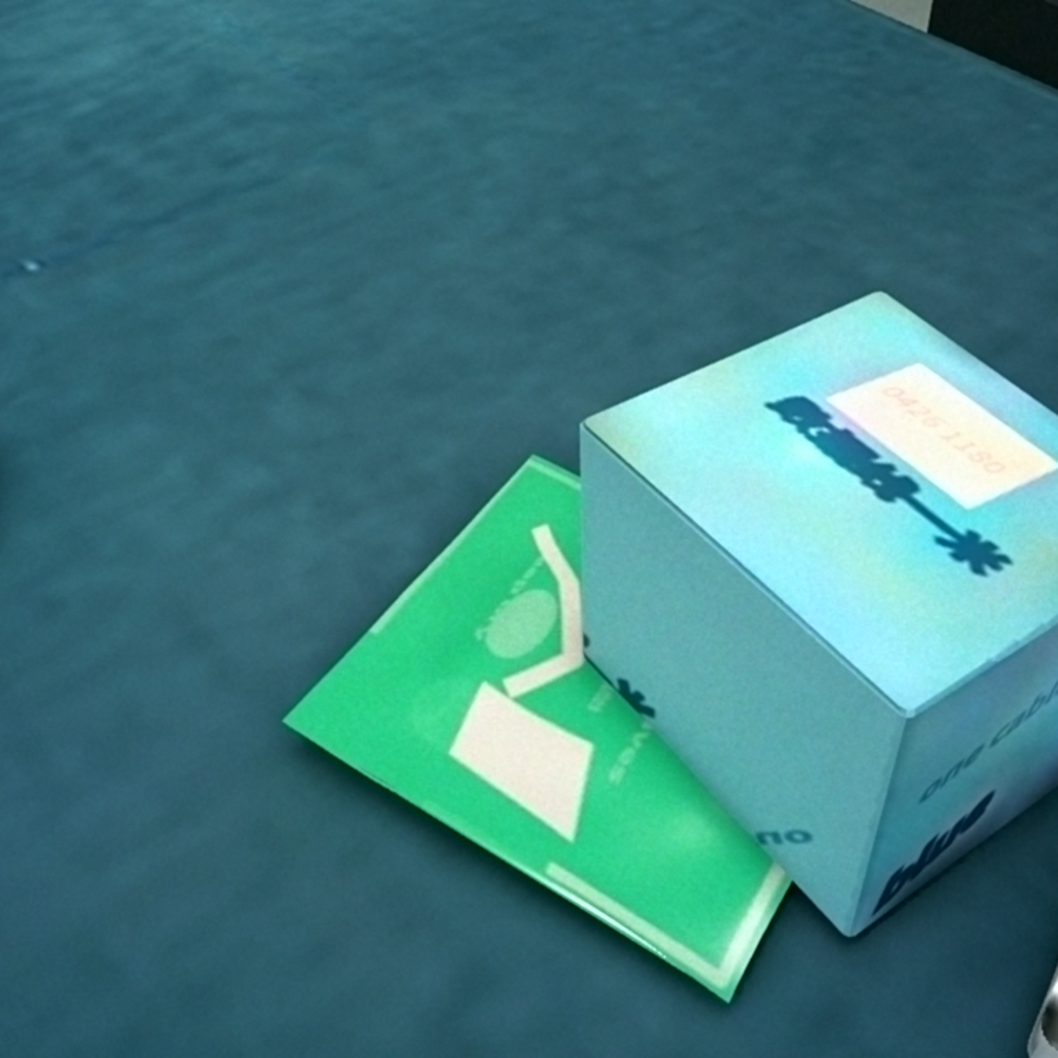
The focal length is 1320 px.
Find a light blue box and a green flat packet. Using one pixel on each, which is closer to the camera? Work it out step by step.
Light blue box: at (988, 645), depth ≈ 19.3 cm
Green flat packet: at (598, 820), depth ≈ 24.0 cm
Comparison: 19.3 < 24.0
Answer: light blue box
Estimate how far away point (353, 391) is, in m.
0.336
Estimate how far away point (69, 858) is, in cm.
24.7
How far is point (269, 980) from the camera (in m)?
0.230
